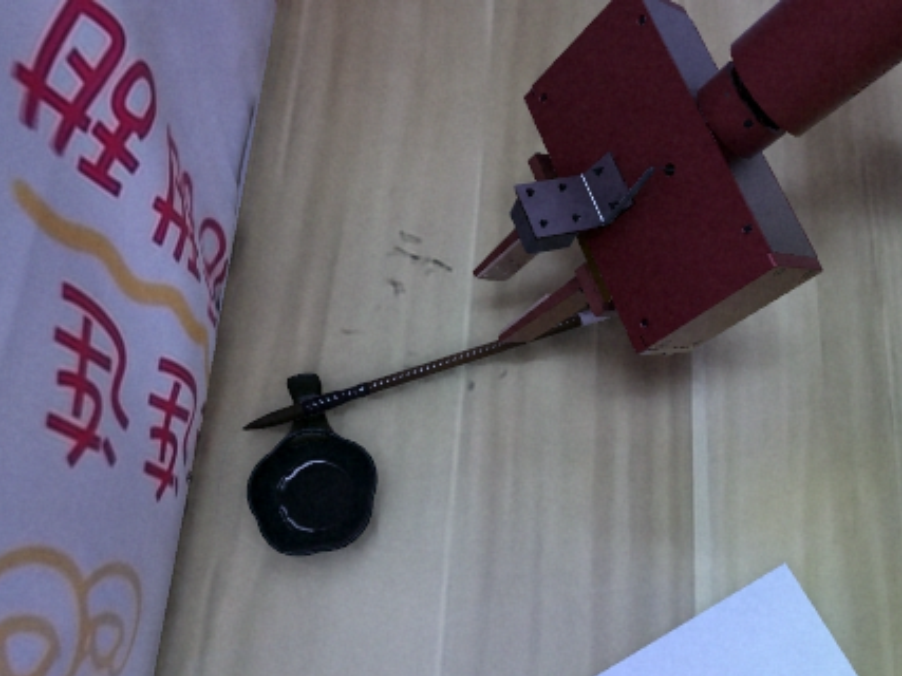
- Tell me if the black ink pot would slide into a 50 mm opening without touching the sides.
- Nope
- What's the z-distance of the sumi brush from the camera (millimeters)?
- About 440 mm
